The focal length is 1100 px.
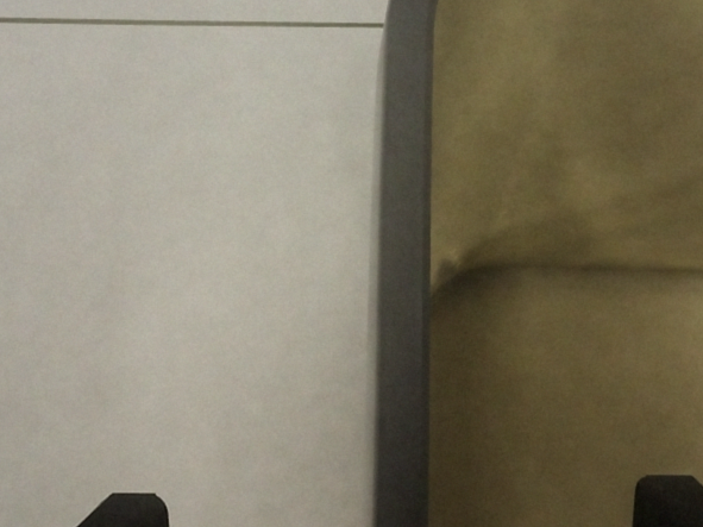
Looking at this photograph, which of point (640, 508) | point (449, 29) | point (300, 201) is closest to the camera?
point (640, 508)

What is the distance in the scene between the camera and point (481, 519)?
34.5cm

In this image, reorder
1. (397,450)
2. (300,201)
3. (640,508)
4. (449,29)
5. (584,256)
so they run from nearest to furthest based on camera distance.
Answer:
(640,508) → (397,450) → (449,29) → (584,256) → (300,201)

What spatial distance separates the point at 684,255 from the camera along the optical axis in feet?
1.138

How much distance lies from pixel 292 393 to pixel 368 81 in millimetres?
114

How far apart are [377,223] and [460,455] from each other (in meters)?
0.211

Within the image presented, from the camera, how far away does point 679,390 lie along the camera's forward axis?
35.7 centimetres

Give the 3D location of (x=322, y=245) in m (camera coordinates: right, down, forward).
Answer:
(-0.010, -0.006, 0.375)

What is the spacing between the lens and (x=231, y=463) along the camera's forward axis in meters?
0.354

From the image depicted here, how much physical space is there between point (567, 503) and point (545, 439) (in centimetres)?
2.1

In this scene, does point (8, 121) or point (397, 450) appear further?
point (8, 121)

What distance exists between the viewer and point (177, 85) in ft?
1.282

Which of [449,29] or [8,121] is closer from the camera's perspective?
[449,29]

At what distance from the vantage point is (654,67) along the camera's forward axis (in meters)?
0.249

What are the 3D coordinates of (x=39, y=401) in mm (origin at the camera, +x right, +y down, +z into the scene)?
(-100, 44, 359)

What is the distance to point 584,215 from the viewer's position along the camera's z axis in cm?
31.9

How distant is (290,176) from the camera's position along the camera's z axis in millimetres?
381

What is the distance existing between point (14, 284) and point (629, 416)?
20.6 centimetres

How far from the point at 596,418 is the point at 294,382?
3.86 inches

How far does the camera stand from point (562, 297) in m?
0.365

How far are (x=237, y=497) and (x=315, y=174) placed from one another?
0.366ft

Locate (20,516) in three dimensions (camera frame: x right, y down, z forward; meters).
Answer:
(-0.103, 0.079, 0.349)

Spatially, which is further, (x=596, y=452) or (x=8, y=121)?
(x=8, y=121)
